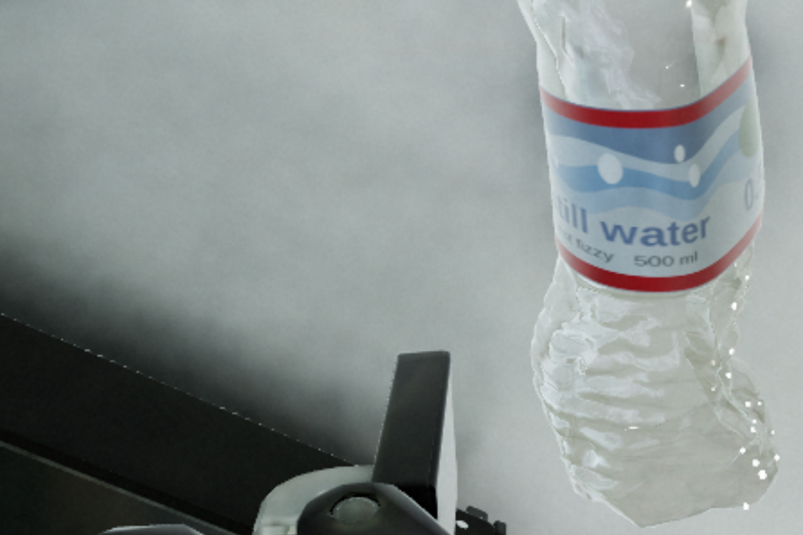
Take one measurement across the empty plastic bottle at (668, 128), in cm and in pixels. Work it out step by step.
True span ≈ 4.0 cm
Endpoints: (545, 131), (759, 127)
Span in the image = √((759 - 545)² + (131 - 127)²) = 214 px
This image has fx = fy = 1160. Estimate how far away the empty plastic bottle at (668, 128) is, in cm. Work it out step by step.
Depth = focal length × true span / span in the image = 1160 × 4.0 / 214 = 21.7 cm
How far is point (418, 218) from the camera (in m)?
0.272
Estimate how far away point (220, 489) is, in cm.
24.6
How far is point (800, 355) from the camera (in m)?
0.299
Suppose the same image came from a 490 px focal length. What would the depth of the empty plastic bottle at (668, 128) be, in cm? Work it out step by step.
Depth = focal length × true span / span in the image = 490 × 4.0 / 214 = 9.2 cm
